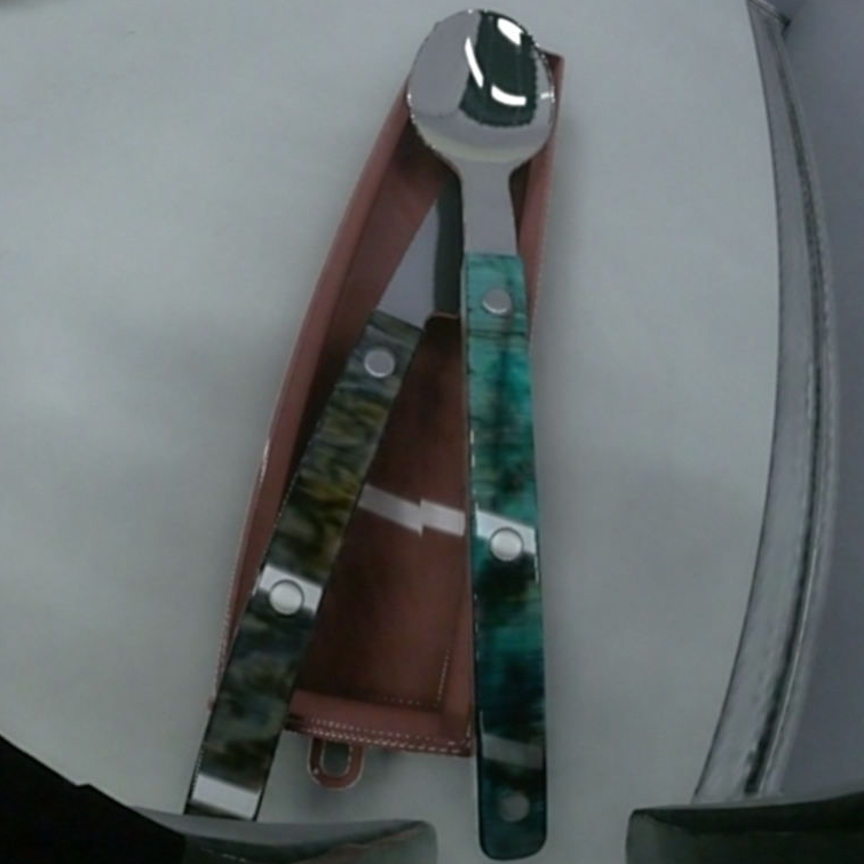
Q: What three-part shift, in the hand's frame, reaches the point at (x=594, y=577)? [inches] Round it. Answer in a sentence.
A: Move 1 inch to the right, 1 inch up and 2 inches forward.
Q: closest to fingertips? the brown handled utensil at (x=364, y=386) / the teal handled spoon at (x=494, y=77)
Answer in a sentence.
A: The answer is the brown handled utensil.
Q: Range to the point at (x=205, y=320)? [inches] Round it. Tell me briefly.
A: Maybe 4 inches.
Q: Is the point at (x=730, y=518) leftward or rightward of the gripper? Tell me briefly.
A: Should be right.
Q: Tell me whether the point at (x=205, y=320) sits left of the fingers. (yes/no)
A: Yes
Q: Would moving the gripper 1.5 inches in its pointing direction leave it still before the point at (x=730, y=518)? (yes/no)
A: Yes
